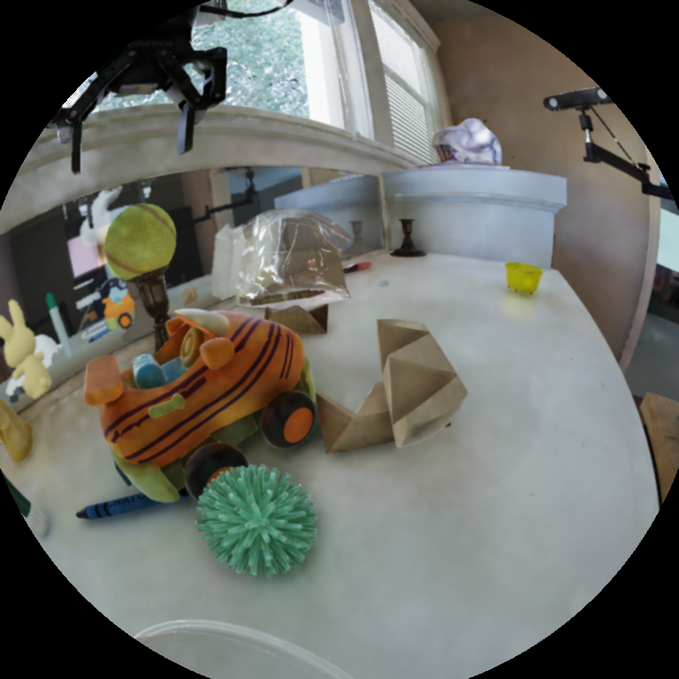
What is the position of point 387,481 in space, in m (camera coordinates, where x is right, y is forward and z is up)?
(0.020, 0.092, -0.060)

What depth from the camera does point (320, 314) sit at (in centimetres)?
22.3

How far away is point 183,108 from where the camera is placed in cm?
11.3

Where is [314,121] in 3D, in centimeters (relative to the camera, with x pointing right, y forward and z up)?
(-4.1, 30.0, 35.8)

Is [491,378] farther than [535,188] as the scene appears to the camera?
No

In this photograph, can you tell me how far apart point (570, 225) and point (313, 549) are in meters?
1.748

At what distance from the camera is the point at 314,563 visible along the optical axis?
6.2cm

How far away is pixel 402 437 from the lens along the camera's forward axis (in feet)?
0.235

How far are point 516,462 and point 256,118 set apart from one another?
0.443 metres

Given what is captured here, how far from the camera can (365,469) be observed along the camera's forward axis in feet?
0.326

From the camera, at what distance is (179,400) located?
78 millimetres

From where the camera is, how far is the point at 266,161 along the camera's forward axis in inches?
12.10

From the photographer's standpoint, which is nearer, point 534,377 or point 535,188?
point 534,377

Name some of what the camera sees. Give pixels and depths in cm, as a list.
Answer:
- tennis ball (142,224): 12.4 cm
- clear plastic bag (301,262): 26.8 cm
- orange toy car (232,364): 9.3 cm
- green pom pom ball (250,537): 4.8 cm
- tan faceted toy (429,383): 8.7 cm
- yellow cup (515,273): 26.7 cm

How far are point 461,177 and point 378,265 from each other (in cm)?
29.7

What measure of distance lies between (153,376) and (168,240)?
122mm

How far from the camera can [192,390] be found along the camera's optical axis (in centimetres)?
8.5

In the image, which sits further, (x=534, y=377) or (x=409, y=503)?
(x=534, y=377)
